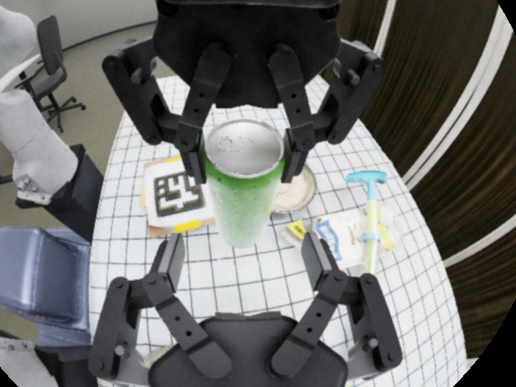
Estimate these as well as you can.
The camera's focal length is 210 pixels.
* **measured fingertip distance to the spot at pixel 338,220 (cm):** 23.8
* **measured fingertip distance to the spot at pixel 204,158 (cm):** 6.3
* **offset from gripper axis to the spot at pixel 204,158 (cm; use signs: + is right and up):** (-2.7, 5.5)
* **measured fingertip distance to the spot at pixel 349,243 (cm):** 23.6
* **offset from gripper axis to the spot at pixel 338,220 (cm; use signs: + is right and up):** (16.4, -10.2)
